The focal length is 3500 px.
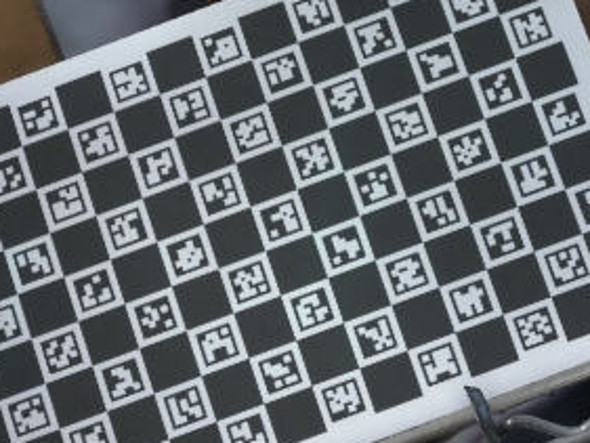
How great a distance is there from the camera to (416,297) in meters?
1.376

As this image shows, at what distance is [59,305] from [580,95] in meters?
0.224

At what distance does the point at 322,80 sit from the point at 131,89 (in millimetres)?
79

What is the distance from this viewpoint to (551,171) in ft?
4.536

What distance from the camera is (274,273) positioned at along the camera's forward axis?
1.390 m

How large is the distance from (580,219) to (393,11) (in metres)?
0.119

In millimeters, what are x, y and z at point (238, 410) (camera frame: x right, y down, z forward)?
(-22, 74, 1374)

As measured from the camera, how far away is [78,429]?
54.48 inches

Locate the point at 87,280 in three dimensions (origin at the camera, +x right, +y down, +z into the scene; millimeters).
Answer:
(-83, 24, 1404)

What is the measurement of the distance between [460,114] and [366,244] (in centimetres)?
6.5

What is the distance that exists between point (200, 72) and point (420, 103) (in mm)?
92

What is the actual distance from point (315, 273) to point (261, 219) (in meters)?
0.033

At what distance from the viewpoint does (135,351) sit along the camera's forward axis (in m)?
1.390

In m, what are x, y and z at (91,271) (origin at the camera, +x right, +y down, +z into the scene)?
(-0.081, 0.020, 1.405)

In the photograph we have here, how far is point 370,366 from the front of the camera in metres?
1.370

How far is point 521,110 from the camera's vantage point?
139.3 cm

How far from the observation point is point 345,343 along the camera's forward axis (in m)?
1.375

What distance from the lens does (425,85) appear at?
140.4 cm
